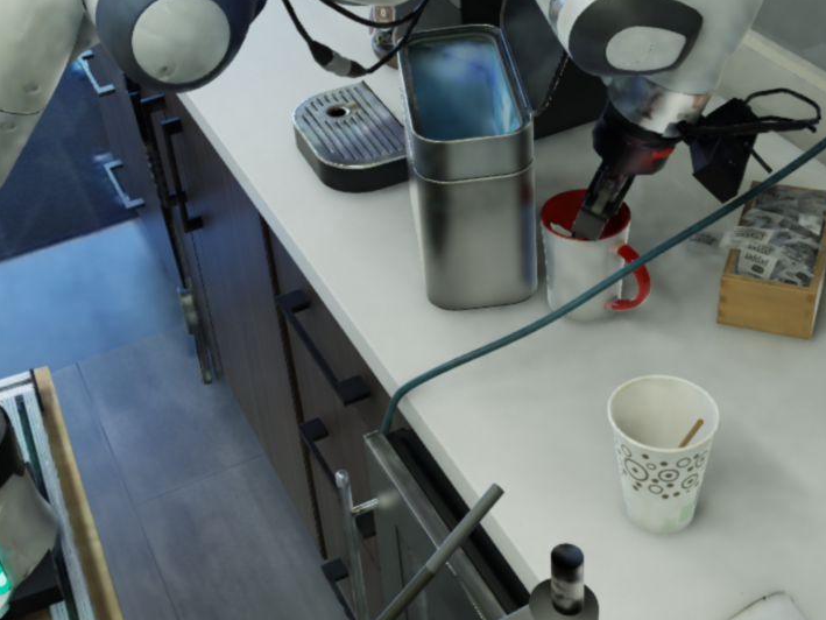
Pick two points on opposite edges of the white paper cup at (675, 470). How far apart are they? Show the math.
True size: about 13.2 cm
Edge pixels: (656, 375), (686, 525)
Size in pixels = sqrt((686 - 656)^2 + (525 - 375)^2) = 153 px
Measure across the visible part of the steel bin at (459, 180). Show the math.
True size: about 32.3 cm
Edge pixels: (479, 23), (506, 305)
Size in pixels = sqrt((506 - 479)^2 + (305 - 23)^2) = 283 px
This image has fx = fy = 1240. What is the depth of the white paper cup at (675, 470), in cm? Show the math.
Distance = focal length * true size / size in pixels = 1240 * 13.2 / 153 = 107.0 cm
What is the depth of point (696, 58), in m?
1.058
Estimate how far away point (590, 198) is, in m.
1.162
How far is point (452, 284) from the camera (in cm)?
130.7
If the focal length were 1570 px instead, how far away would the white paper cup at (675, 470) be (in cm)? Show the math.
Distance = focal length * true size / size in pixels = 1570 * 13.2 / 153 = 135.5 cm
